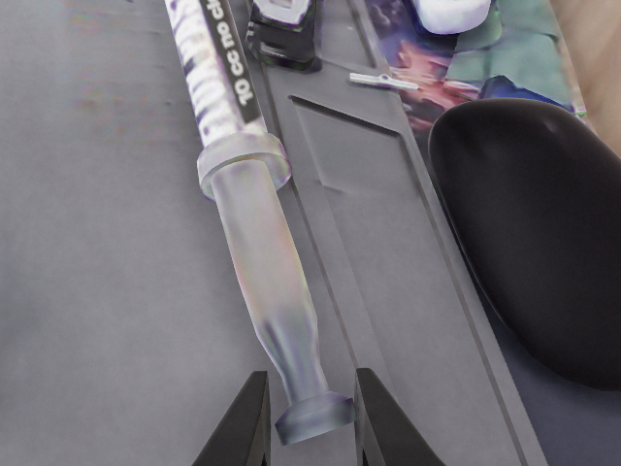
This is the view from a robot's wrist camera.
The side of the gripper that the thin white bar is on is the right.
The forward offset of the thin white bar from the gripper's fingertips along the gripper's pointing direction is 5 in.
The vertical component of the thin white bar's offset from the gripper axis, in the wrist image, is 1 in up.
